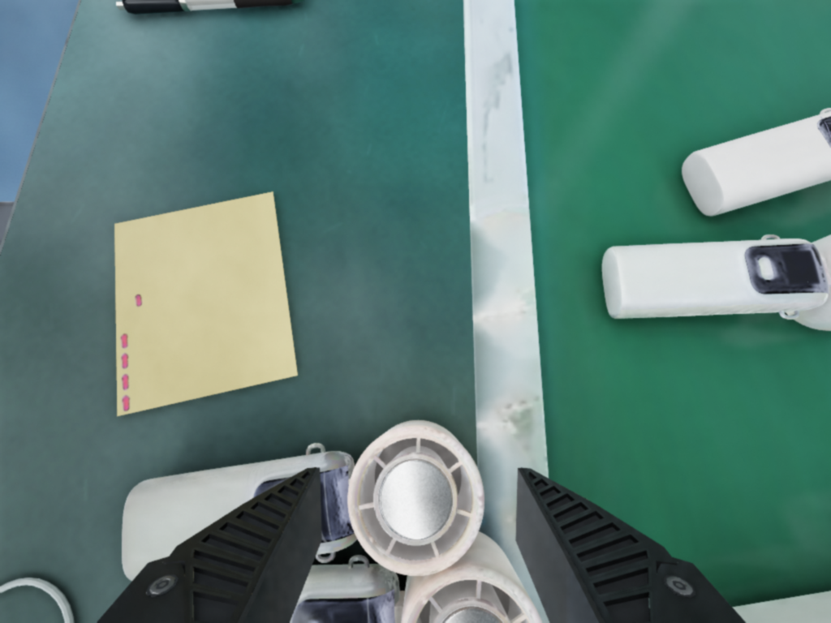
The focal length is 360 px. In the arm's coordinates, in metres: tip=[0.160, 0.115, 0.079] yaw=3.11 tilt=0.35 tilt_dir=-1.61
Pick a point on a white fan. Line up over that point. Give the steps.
White fan: at (718, 291)
Where the gripper would land: (418, 486)
Offset right in the image ≈ 0.165 m
Offset up in the image ≈ 0.092 m
Image right, in the arm's axes = (cos(yaw), sin(yaw)) = (cos(3.11), sin(3.11)) = (-1.000, 0.032)
Image up, in the arm's axes = (-sin(yaw), cos(yaw)) = (-0.032, -1.000)
Move = offset right × image right + offset up × image up = 0.165 × (-1.000, 0.032) + 0.092 × (-0.032, -1.000) = (-0.168, -0.087) m
Target = tip + move = (0.160, 0.115) + (-0.168, -0.087) = (-0.008, 0.028) m
Length of the move = √((-0.168)² + (-0.087)²) = 0.189 m
Lined up before moving (within 0.02 m)? 0.189 ≥ 0.02, so no
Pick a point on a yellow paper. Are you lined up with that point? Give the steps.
Yellow paper: at (187, 312)
Where the gripper would land: (418, 486)
Offset right in the image ≈ -0.138 m
Offset up in the image ≈ 0.085 m
Image right, in the arm's axes = (cos(yaw), sin(yaw)) = (cos(3.11), sin(3.11)) = (-1.000, 0.032)
Image up, in the arm's axes = (-sin(yaw), cos(yaw)) = (-0.032, -1.000)
Move = offset right × image right + offset up × image up = -0.138 × (-1.000, 0.032) + 0.085 × (-0.032, -1.000) = (0.135, -0.089) m
Target = tip + move = (0.160, 0.115) + (0.135, -0.089) = (0.295, 0.026) m
Length of the move = √(0.135² + (-0.089)²) = 0.162 m
Lined up (within 0.02 m)? 0.162 ≥ 0.02, so no
